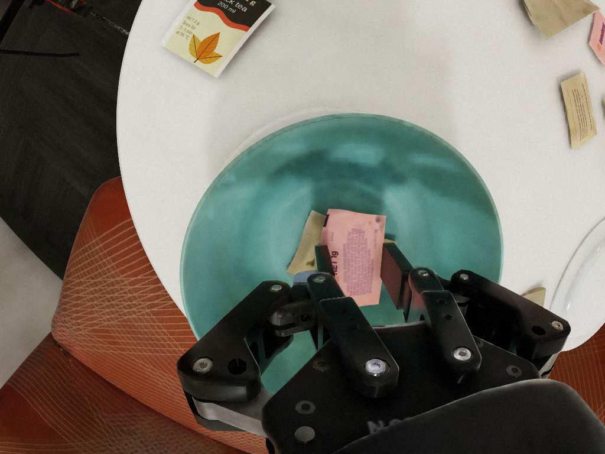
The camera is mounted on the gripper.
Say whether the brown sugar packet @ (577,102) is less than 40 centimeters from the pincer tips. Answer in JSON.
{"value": true}
